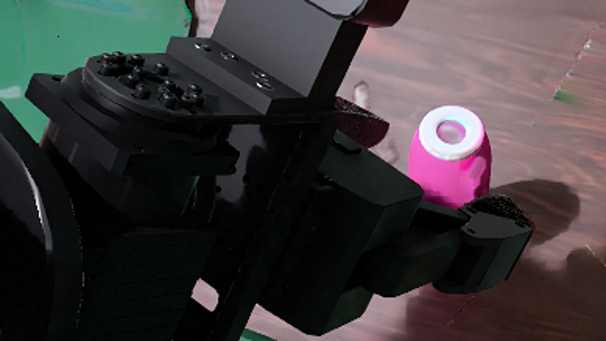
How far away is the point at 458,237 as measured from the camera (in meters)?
0.406

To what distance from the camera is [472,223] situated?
417 mm

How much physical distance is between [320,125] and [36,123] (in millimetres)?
339

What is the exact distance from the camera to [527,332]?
544mm

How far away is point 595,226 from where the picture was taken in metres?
0.573

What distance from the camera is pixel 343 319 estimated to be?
0.380 metres

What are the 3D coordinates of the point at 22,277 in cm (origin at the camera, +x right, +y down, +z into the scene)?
(-6.4, 2.5, 24.9)

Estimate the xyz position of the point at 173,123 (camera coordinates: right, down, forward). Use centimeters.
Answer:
(-3.2, -1.2, 26.5)

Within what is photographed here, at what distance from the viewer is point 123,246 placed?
0.871ft

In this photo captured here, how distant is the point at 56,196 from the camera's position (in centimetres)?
25.1

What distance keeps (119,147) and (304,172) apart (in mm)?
86

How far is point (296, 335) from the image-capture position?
1.817 ft

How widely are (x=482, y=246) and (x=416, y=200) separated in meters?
0.052

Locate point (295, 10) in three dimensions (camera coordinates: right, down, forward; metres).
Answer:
(-0.002, -0.047, 0.307)

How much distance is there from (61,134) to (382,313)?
0.318 m

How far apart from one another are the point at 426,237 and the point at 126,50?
12.32 inches

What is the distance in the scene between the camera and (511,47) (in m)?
0.644
